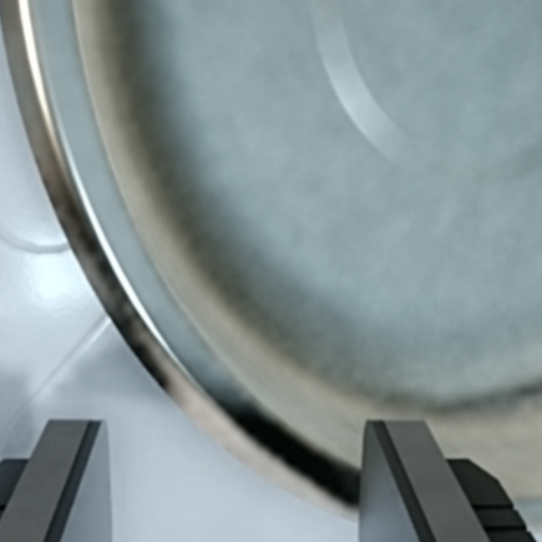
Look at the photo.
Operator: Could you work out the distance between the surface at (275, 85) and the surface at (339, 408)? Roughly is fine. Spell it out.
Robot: Five centimetres.
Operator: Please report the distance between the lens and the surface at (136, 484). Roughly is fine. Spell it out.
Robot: Fourteen centimetres.
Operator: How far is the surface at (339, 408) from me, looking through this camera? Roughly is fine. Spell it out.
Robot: Thirteen centimetres.
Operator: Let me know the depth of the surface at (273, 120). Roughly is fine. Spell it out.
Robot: Thirteen centimetres.
